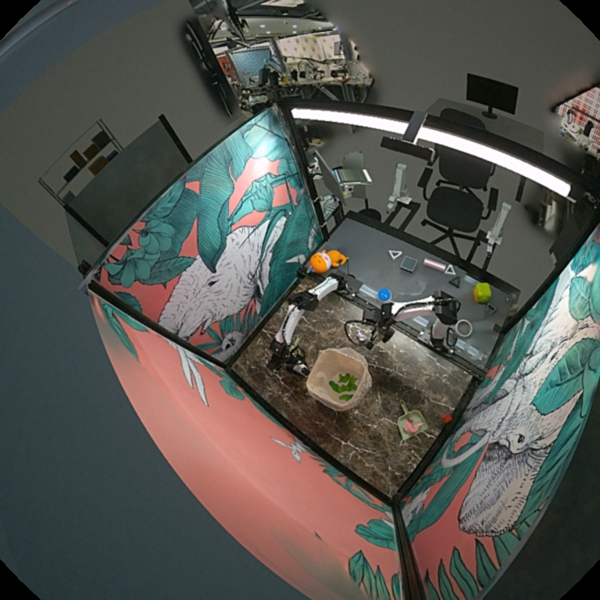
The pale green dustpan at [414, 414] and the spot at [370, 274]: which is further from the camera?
spot at [370, 274]

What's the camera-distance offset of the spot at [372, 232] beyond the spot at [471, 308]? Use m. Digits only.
0.41

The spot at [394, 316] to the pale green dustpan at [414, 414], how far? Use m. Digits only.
0.52

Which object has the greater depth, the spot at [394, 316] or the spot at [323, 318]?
spot at [323, 318]

